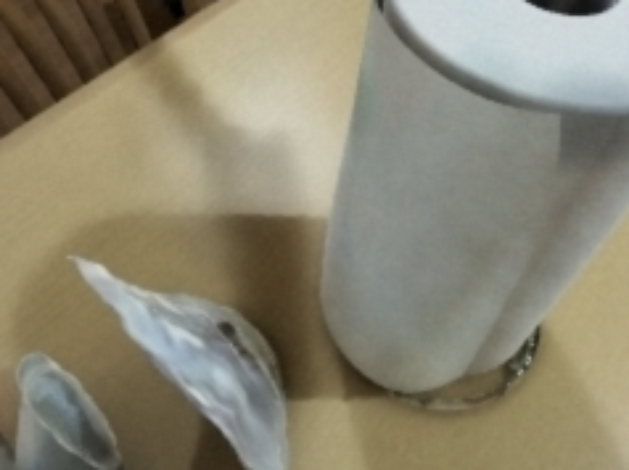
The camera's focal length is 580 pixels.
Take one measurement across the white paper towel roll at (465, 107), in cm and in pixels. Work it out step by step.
True span ~ 13.3 cm
Opposite edges: (367, 30), (615, 226)
Apparent span = sqrt((615 - 367)**2 + (226 - 30)**2) = 316 px
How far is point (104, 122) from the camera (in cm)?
55.8
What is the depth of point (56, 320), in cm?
43.8
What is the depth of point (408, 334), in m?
0.323
